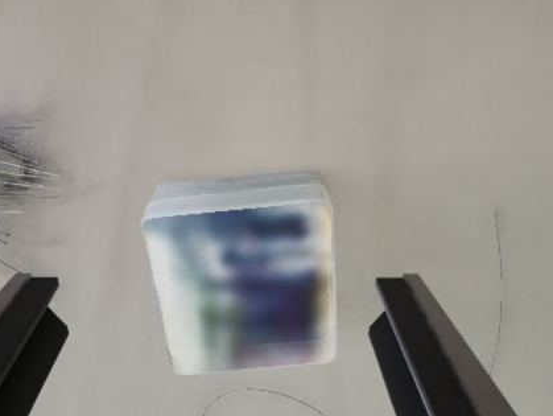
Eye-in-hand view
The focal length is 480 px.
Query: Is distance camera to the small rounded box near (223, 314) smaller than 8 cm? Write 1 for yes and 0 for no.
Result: 0
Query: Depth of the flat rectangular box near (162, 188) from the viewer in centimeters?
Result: Around 18.3 cm.
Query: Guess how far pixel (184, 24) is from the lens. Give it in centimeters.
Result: Estimated at 16.6 cm.
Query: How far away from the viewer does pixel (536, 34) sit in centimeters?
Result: The camera is 17.5 cm from pixel (536, 34).
